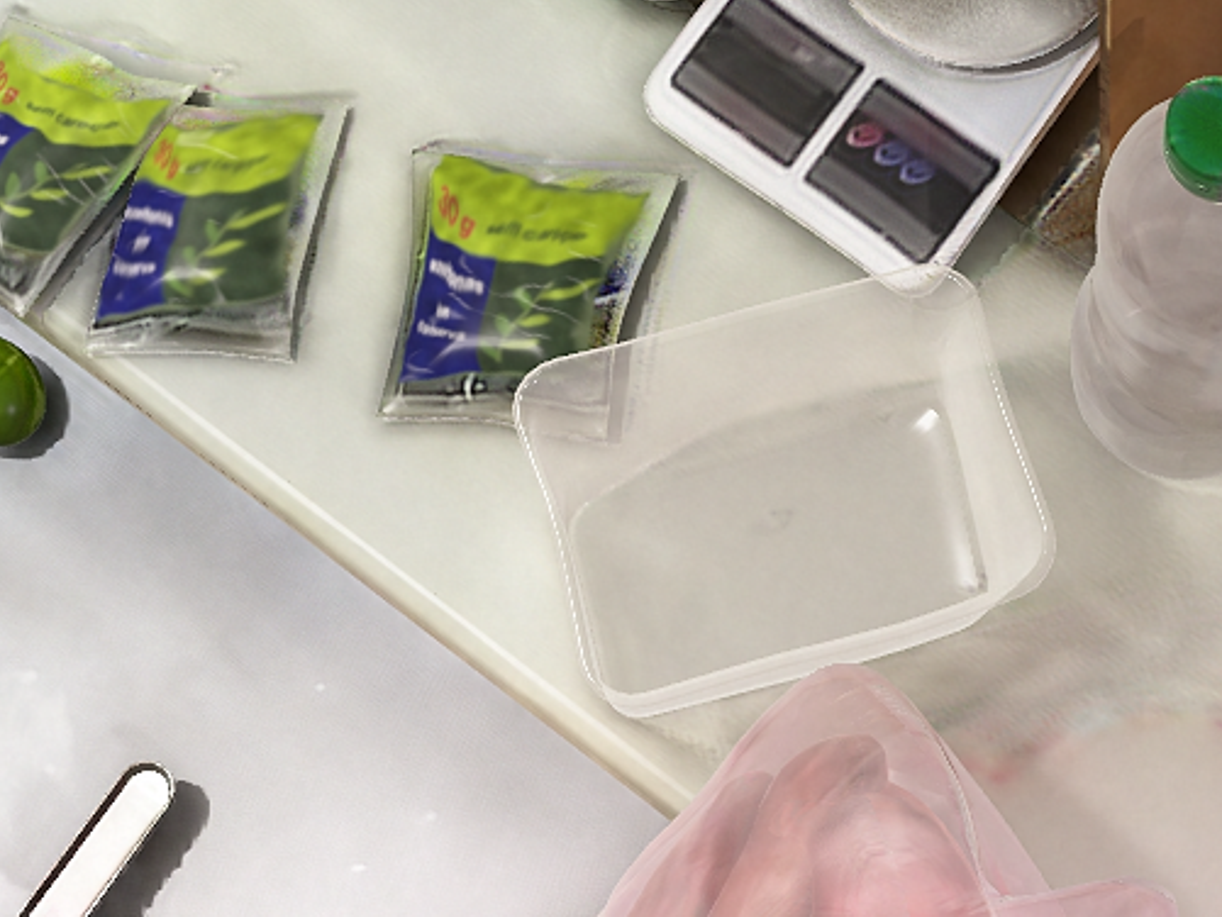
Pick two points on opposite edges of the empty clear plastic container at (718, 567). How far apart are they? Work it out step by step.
True span ≈ 20.0 cm
Opposite edges: (556, 550), (1017, 428)
Apparent span = sqrt((1017 - 556)^2 + (550 - 428)^2) = 477 px
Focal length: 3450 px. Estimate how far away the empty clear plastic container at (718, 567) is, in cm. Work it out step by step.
Distance from the camera = focal length * true span / apparent span = 3450 * 20.0 / 477 = 144.7 cm
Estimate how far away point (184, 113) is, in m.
1.519
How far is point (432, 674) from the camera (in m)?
1.532
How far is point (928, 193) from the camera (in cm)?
143.9
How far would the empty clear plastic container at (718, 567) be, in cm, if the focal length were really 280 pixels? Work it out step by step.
Distance from the camera = focal length * true span / apparent span = 280 * 20.0 / 477 = 11.7 cm
